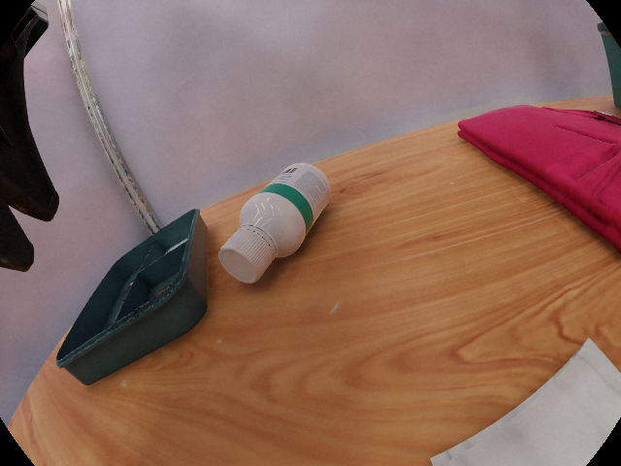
From where the picture was taken, the white bottle at 285,224 is about 14.3 centimetres away.
The spot at pixel 457,116 lies at roughly 32.3 centimetres from the camera.
The range from the camera to the dark green tray at 93,359 is 10.9 centimetres.
